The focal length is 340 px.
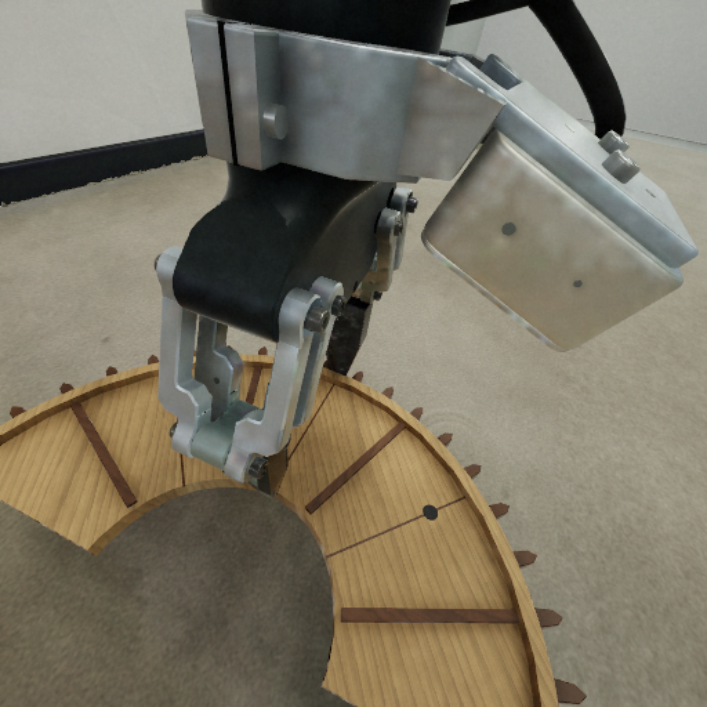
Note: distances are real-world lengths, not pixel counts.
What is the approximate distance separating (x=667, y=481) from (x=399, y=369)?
24.0 cm

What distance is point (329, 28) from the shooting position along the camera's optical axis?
0.180 feet

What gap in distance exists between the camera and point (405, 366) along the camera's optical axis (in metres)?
0.347

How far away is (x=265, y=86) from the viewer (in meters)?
0.055

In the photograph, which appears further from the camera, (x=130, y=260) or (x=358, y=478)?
(x=130, y=260)

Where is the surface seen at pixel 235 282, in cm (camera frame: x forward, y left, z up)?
(6.8, 2.4, 1.4)

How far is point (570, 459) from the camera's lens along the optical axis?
28.9 centimetres

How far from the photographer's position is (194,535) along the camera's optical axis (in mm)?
215

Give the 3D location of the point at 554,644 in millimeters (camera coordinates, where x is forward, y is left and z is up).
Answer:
(196, -115, -167)

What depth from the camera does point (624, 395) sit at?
353 millimetres

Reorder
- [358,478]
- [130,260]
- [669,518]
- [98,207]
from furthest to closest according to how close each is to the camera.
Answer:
1. [98,207]
2. [130,260]
3. [669,518]
4. [358,478]

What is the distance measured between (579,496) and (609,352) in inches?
8.58

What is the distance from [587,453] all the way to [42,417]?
376 millimetres

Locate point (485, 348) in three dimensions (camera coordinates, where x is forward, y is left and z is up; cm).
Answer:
(38.2, -14.7, 0.5)

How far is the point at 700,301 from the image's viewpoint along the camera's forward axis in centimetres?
52.4

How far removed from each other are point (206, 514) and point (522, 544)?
21.4cm

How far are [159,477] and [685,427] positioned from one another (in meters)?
0.444

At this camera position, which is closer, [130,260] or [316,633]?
[316,633]

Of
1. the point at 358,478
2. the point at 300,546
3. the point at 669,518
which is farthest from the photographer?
the point at 669,518

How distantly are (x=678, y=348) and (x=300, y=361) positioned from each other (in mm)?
544

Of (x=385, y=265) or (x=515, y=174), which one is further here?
(x=385, y=265)

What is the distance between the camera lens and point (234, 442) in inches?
3.43

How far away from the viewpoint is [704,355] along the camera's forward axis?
42.2 centimetres
